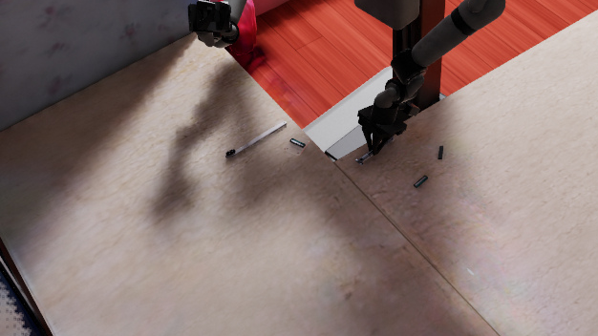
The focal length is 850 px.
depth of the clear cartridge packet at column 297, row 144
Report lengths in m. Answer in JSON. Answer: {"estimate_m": 2.06}
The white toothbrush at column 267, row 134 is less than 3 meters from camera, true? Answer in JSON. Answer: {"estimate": true}
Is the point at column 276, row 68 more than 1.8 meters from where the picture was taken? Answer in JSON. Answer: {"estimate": true}
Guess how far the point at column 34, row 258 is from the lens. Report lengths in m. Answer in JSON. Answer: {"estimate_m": 1.92}
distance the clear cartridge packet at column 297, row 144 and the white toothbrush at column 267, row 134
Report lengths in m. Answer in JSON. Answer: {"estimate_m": 0.08}
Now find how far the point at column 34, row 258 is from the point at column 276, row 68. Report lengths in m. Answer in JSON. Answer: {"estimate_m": 1.44}
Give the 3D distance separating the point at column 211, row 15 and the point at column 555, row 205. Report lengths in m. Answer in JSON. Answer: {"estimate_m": 0.88}
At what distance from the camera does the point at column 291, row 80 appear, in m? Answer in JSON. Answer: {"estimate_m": 3.09}
